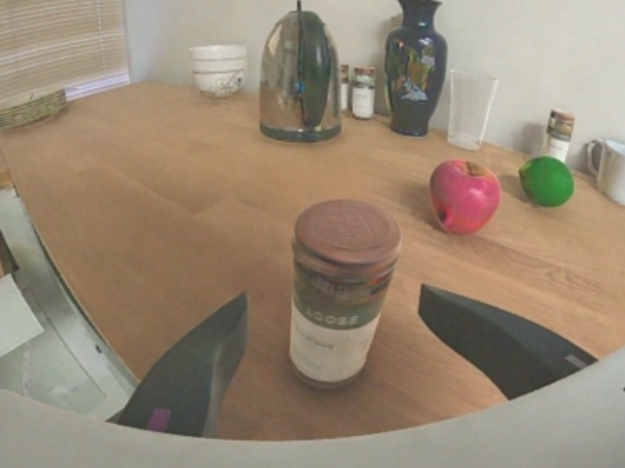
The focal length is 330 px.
* **estimated depth of the red apple located at (468, 191) (cm):** 25.8
* **distance the dark blue vase located at (408, 60) to the red apple located at (468, 191) (cm):** 32.7
* **viewer distance to the spice jar located at (327, 354) (cm):** 14.9
* **the silver kettle located at (307, 60) width across (cm):** 13.5
* **more remote of the dark blue vase located at (408, 60) and the silver kettle located at (307, 60):** dark blue vase
